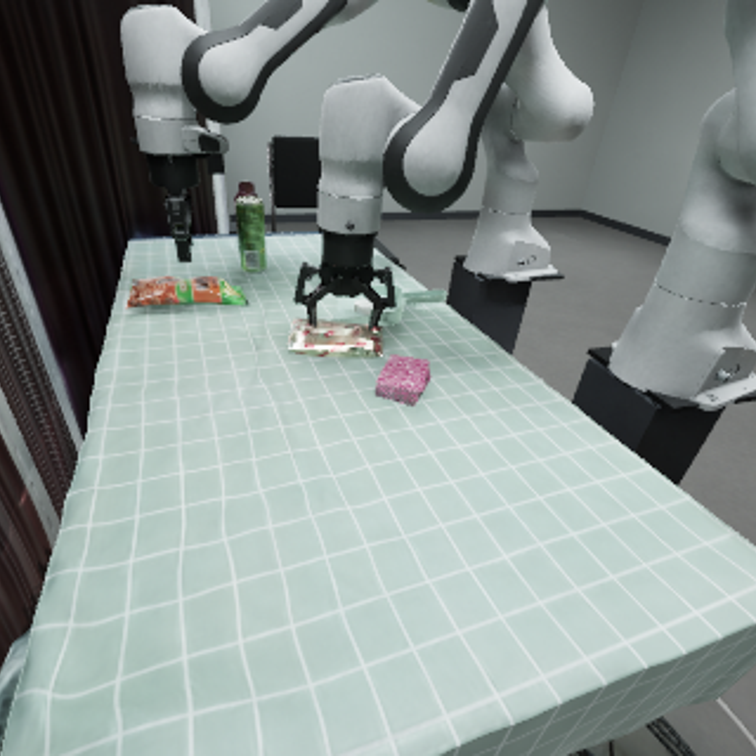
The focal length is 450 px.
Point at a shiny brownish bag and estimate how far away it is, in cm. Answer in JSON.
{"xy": [298, 341], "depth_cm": 68.4}
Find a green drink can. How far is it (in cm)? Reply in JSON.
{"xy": [251, 237], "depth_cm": 93.5}
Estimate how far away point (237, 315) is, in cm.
79.6
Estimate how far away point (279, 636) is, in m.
0.333
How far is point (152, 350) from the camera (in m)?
0.674
